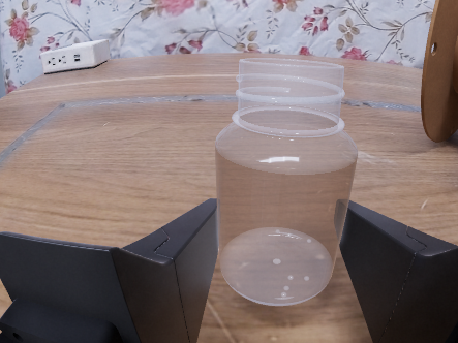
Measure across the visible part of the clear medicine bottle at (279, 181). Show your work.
Actual size ≈ 4.0 cm
Endpoints: (216, 181), (353, 181)
Size in pixels = 353 - 216 = 137 px
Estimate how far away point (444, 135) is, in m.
0.25
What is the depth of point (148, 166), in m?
0.20
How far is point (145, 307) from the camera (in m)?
0.04
